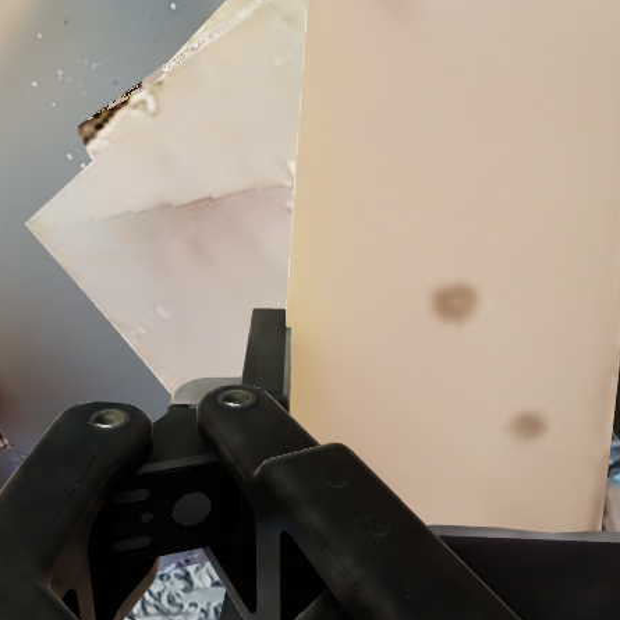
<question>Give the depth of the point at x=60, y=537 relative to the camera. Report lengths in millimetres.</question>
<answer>93 mm.</answer>
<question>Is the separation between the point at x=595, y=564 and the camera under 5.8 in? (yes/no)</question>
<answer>Yes.</answer>
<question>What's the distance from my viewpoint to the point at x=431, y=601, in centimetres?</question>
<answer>8 cm.</answer>
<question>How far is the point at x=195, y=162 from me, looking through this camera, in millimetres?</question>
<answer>308 mm.</answer>
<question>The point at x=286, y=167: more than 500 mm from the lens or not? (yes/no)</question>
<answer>No.</answer>
